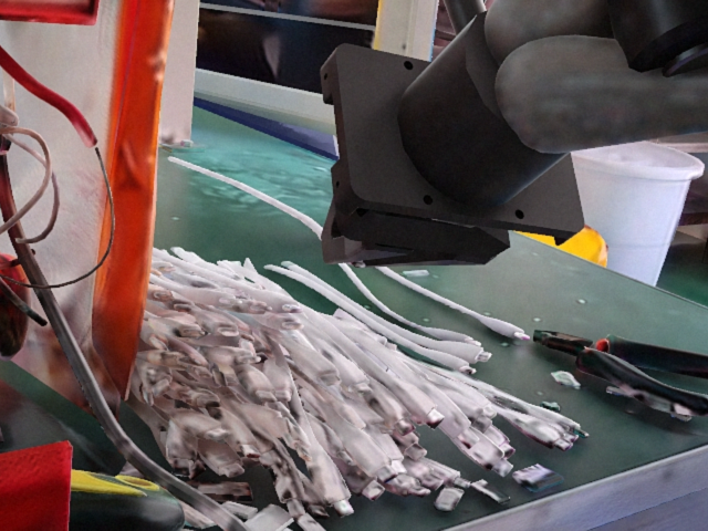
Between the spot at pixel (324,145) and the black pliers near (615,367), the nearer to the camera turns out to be the black pliers near (615,367).
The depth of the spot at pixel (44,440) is 50 centimetres.
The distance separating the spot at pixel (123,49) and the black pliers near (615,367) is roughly 33 centimetres.
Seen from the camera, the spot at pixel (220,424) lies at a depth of 48 centimetres.
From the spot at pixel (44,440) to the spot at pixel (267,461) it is 10 centimetres.
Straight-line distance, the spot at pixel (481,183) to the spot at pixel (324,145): 178 centimetres.
